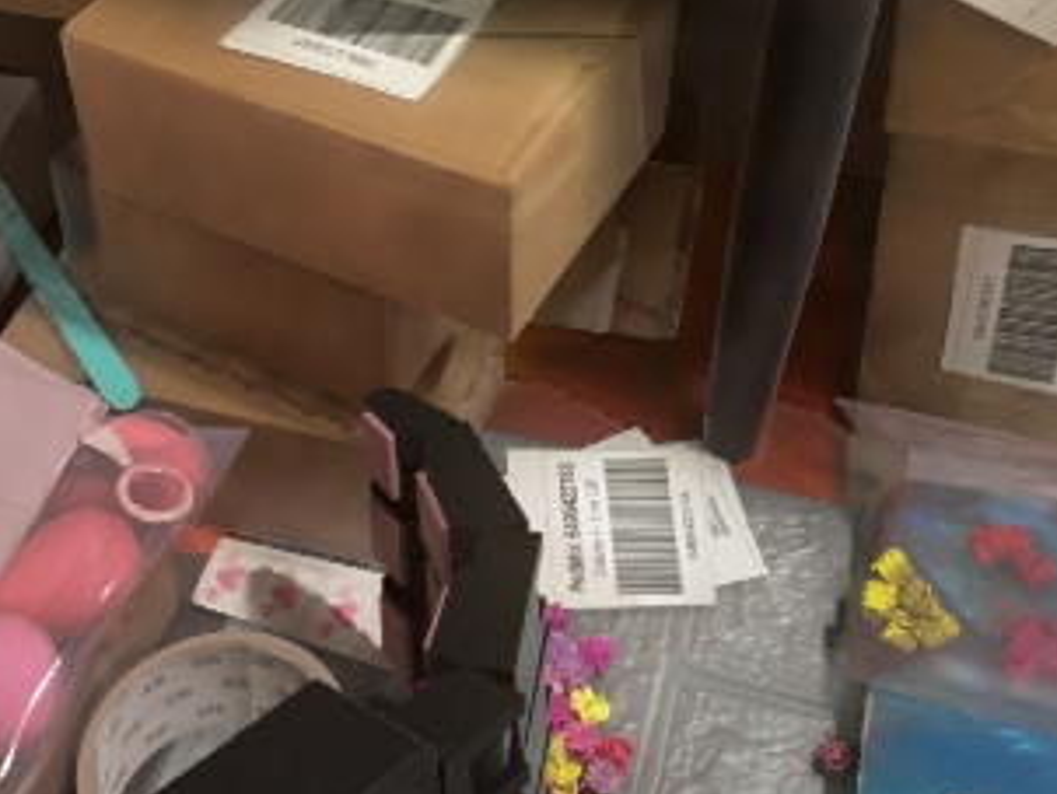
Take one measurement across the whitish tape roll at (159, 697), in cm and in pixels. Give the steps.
Physical size ≈ 8.0 cm
Edges: (77, 773), (290, 643)
Apparent size = √((290 − 77)² + (773 − 643)²) = 250 px
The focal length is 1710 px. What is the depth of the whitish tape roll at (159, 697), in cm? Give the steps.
Distance from the camera = focal length × physical size / apparent size = 1710 × 8.0 / 250 = 54.7 cm
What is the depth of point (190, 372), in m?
0.632
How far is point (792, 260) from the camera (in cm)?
60.3
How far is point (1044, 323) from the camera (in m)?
0.634
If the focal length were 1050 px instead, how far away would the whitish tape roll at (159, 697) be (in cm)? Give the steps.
Distance from the camera = focal length × physical size / apparent size = 1050 × 8.0 / 250 = 33.6 cm
